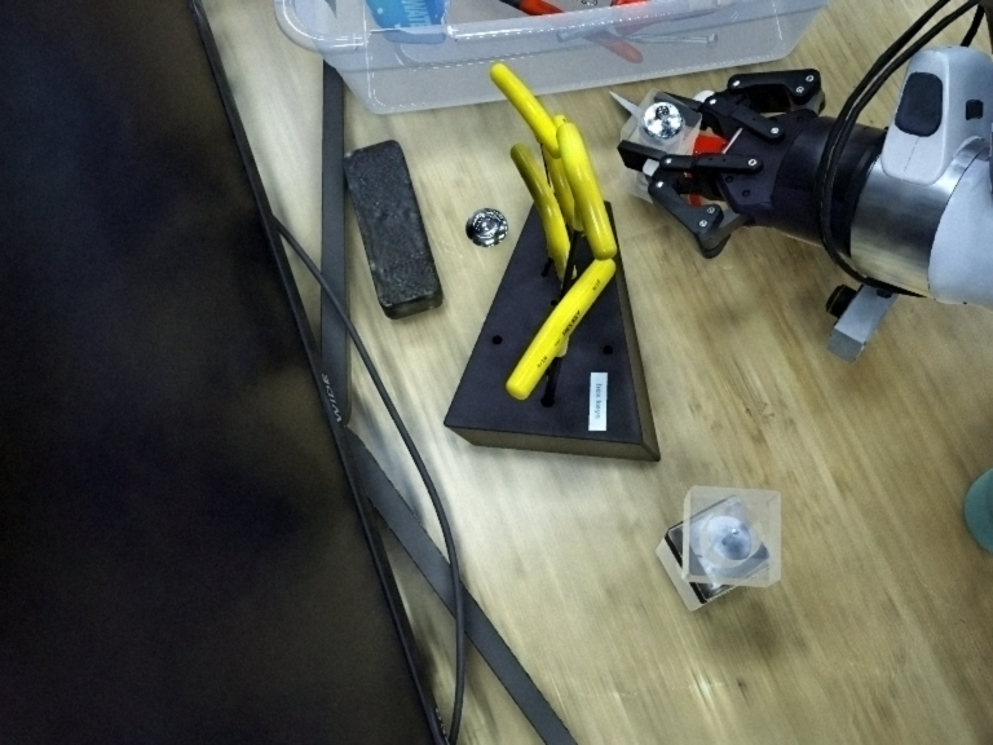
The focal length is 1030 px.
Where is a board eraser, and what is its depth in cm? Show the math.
Location: (389, 201)
Endpoints: (368, 146), (415, 314)
Span in the image = √((415 − 368)² + (314 − 146)²) = 174 px
Actual span ≈ 13.2 cm
Depth = focal length × actual span ÷ span in the image = 1030 × 13.2 ÷ 174 = 78.1 cm
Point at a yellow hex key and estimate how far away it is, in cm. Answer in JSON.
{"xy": [538, 190], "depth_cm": 63.7}
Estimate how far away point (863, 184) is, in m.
0.568
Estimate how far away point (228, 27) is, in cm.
84.0
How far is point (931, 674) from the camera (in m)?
0.657
